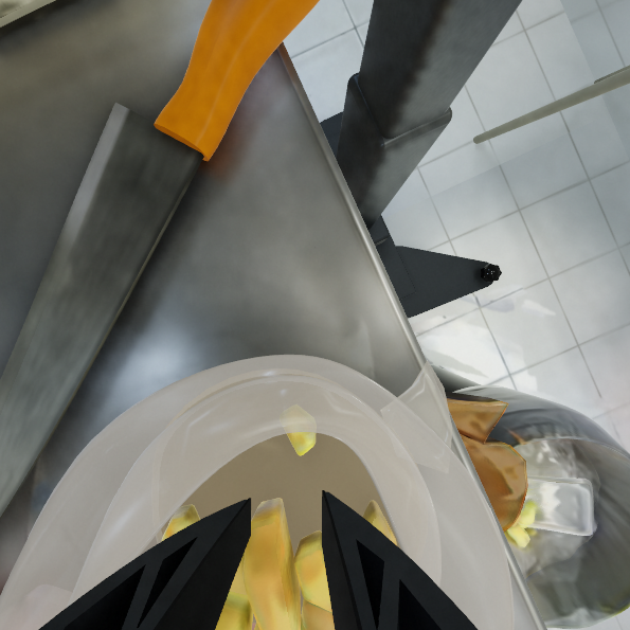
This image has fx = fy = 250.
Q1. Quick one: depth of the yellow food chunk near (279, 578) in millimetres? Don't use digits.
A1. One hundred three millimetres

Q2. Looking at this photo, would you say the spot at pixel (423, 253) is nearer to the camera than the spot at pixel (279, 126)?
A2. No

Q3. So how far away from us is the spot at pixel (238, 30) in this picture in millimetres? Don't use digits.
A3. One hundred one millimetres

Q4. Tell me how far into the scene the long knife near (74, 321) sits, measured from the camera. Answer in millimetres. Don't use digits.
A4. One hundred thirteen millimetres

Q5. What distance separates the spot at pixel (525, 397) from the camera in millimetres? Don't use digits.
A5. Five hundred thirty-nine millimetres

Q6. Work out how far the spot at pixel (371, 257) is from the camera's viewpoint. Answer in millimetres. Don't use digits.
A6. One hundred twenty-four millimetres

